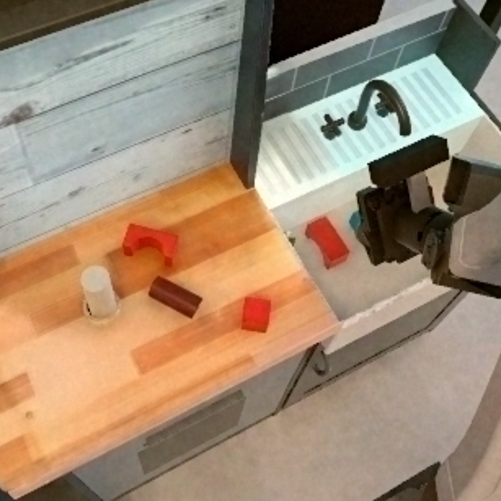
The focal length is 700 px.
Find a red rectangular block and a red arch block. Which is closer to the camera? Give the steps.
Red rectangular block: pixel (330, 235), depth ≈ 91.5 cm
Red arch block: pixel (146, 239), depth ≈ 80.5 cm
Comparison: 80.5 < 91.5
Closer: red arch block
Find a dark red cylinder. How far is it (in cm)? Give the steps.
Pixel: (159, 292)
Endpoints: (151, 285), (197, 308)
Size in the image = √((197 - 151)² + (308 - 285)²) = 51 px
Actual size ≈ 5.7 cm
Depth = focal length × actual size / size in the image = 700 × 5.7 / 51 = 78.2 cm
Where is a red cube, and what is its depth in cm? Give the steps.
Pixel: (253, 315)
Endpoints: (253, 330), (258, 298)
Size in the image = √((258 - 253)² + (330 - 298)²) = 32 px
Actual size ≈ 3.6 cm
Depth = focal length × actual size / size in the image = 700 × 3.6 / 32 = 78.8 cm
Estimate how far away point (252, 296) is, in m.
0.801
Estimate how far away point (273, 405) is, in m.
1.152
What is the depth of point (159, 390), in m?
0.743
